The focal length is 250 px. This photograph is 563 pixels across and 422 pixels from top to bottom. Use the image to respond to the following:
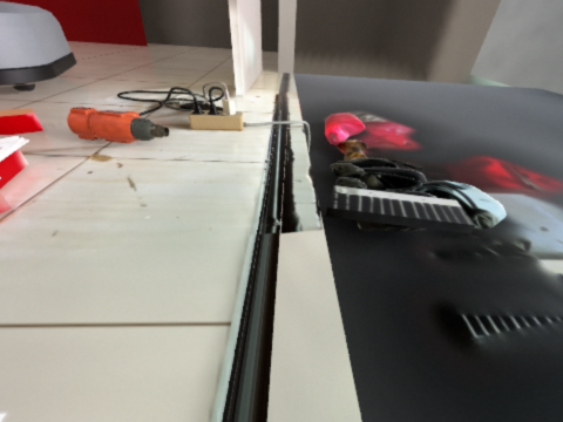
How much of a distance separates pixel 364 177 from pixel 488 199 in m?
0.363

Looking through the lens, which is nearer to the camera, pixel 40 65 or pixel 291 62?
pixel 40 65

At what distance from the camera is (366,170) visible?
79.9 cm

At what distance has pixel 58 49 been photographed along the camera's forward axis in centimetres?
112.2

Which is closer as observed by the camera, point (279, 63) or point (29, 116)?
point (29, 116)

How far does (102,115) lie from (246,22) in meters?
0.795

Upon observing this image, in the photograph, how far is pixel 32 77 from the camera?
95.9 centimetres

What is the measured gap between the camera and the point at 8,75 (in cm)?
91.5

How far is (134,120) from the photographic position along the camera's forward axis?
65.2 centimetres

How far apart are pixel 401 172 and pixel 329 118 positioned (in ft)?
2.059

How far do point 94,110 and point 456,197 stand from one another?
101.3 cm

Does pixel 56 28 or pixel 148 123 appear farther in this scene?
pixel 56 28

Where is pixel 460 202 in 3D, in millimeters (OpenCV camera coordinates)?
(531, -27, 686)

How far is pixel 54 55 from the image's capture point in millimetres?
1076

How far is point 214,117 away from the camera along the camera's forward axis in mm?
764

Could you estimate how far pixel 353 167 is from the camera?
734 millimetres

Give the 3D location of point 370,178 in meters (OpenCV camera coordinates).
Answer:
(0.298, -0.105, 0.786)
